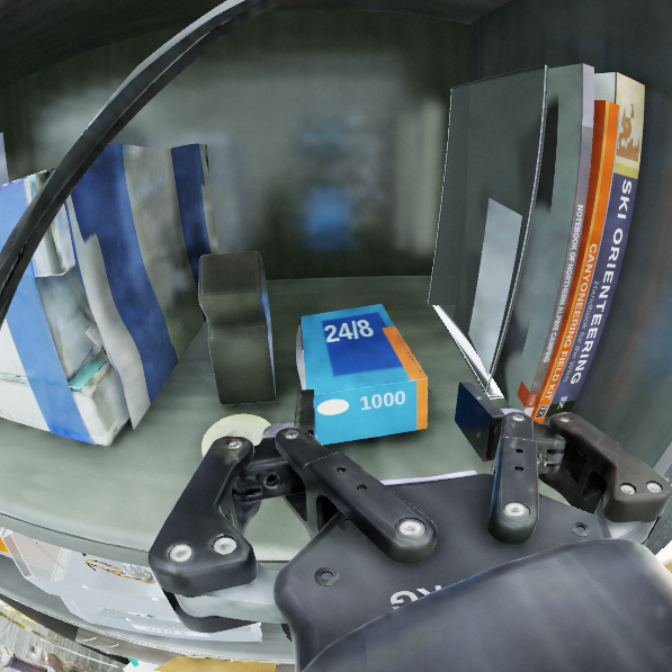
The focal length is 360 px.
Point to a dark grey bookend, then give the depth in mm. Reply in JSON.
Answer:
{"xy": [475, 204], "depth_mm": 257}

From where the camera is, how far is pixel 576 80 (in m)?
0.121

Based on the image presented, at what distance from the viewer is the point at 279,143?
1.230ft

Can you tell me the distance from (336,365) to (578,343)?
15.8 cm

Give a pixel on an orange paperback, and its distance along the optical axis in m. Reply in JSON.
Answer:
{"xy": [601, 140], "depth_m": 0.130}

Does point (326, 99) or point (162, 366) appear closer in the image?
point (162, 366)

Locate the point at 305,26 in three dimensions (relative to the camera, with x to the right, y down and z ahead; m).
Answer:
(-0.034, -0.346, 0.302)

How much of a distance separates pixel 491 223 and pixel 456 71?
10.39 inches

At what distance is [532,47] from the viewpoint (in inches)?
8.24

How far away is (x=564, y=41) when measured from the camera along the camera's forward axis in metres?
0.170

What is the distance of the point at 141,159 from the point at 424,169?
1.044 ft

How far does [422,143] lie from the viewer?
0.382 meters

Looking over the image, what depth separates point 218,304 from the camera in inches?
8.61

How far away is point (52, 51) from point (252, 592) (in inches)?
20.68

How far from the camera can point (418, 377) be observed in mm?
199

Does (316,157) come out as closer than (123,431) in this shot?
No

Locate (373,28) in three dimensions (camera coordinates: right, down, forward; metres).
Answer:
(0.043, -0.348, 0.306)

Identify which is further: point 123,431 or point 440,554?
point 123,431

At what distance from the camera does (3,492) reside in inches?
6.26
